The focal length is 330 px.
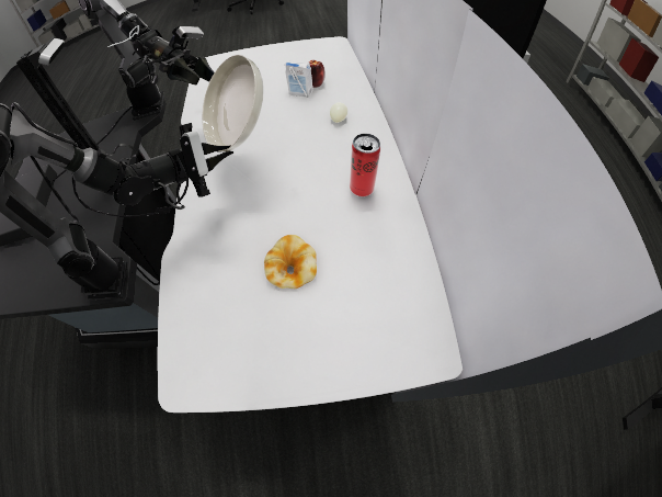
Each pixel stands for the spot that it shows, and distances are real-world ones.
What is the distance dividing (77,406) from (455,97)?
186.6 cm

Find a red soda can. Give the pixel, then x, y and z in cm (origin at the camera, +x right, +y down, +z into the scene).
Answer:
[360,181], at (6.2, -14.1, 68.2)

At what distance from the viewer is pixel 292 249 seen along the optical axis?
0.625m

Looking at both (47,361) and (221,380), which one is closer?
(221,380)

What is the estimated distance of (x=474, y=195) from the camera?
465 mm

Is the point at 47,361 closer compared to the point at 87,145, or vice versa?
the point at 87,145

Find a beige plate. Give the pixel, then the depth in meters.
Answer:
(223,113), 0.655 meters

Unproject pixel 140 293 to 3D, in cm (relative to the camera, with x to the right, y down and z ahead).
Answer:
(-57.3, 13.4, 87.0)

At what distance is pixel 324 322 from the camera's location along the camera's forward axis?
0.605m

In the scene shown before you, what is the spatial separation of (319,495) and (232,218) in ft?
3.583

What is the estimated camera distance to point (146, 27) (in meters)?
0.596

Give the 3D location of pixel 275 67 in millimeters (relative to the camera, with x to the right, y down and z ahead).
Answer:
(-175, -619, 993)

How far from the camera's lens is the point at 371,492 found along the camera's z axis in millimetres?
1034

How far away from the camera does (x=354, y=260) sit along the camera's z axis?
2.176 feet

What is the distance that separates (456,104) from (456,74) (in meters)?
0.049

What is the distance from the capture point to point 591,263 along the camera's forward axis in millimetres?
239

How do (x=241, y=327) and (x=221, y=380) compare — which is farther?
(x=241, y=327)

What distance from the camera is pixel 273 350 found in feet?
1.900

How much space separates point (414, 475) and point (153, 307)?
1.176 metres
